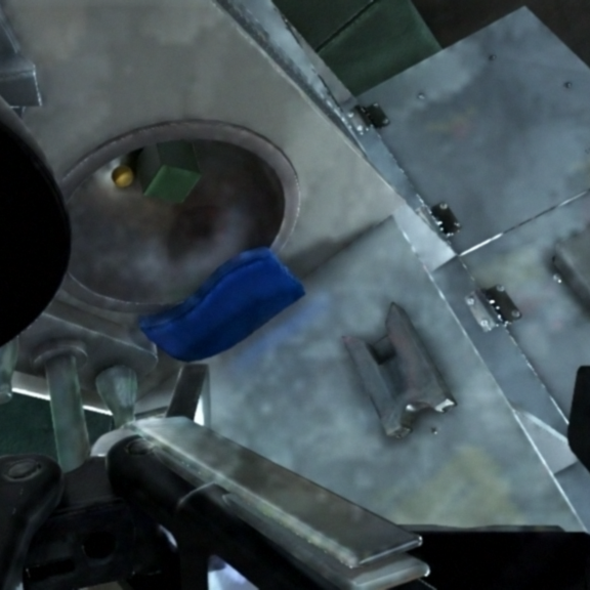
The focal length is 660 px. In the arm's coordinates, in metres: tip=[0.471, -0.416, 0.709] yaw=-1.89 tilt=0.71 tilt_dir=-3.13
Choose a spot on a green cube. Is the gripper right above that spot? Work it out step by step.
Green cube: pixel (160, 167)
Where the gripper would land: above the picture
Error right in the picture: about -0.035 m
Error up in the picture: about -0.138 m
Picture right, in the arm's axes = (cos(yaw), sin(yaw)) = (cos(-1.89), sin(-1.89)) = (-0.314, -0.949)
Picture up, in the arm's axes = (-sin(yaw), cos(yaw)) = (0.949, -0.314)
Move = error right * picture right + error up * picture up = -0.035 * (-0.314, -0.949) + (-0.138) * (0.949, -0.314) = (-0.120, 0.077) m
Goal = tip + move = (0.471, -0.416) + (-0.120, 0.077) = (0.351, -0.339) m
Length of the move = sqrt((-0.120)^2 + 0.077^2) = 0.143 m
Lined up (within 0.02 m)? 0.143 >= 0.02, so no
